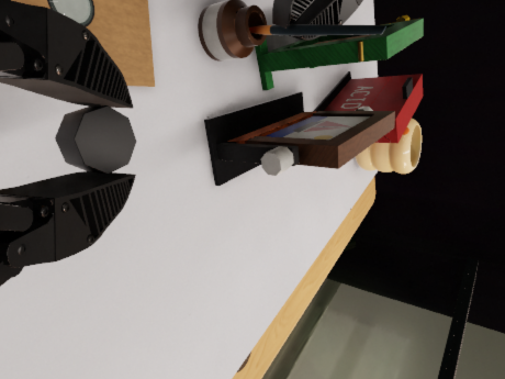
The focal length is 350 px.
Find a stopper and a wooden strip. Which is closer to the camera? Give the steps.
Stopper: at (93, 132), depth ≈ 16.2 cm
Wooden strip: at (279, 126), depth ≈ 39.7 cm
Compare the depths: 16.2 < 39.7
Answer: stopper
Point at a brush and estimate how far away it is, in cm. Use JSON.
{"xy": [373, 30], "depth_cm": 22.8}
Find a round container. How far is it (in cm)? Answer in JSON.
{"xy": [226, 30], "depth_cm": 31.8}
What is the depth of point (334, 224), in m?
0.641
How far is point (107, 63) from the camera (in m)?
0.148
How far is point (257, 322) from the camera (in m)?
0.473
